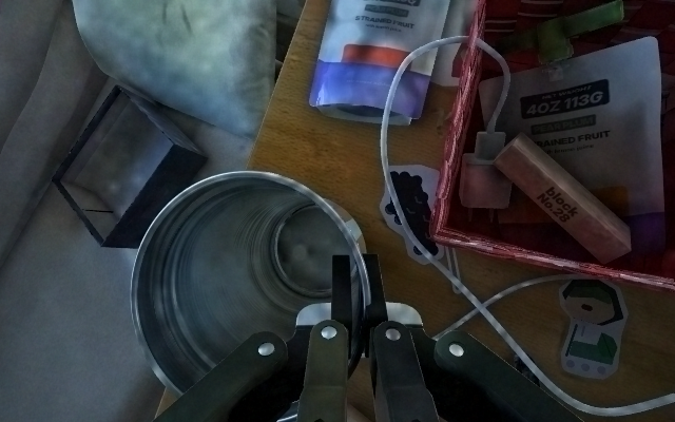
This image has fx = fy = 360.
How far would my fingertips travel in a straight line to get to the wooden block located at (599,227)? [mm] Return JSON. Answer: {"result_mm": 123}
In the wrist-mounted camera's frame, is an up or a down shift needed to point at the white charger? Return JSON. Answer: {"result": "up"}
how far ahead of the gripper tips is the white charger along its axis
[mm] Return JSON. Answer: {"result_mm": 70}
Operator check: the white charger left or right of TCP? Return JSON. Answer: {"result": "right"}
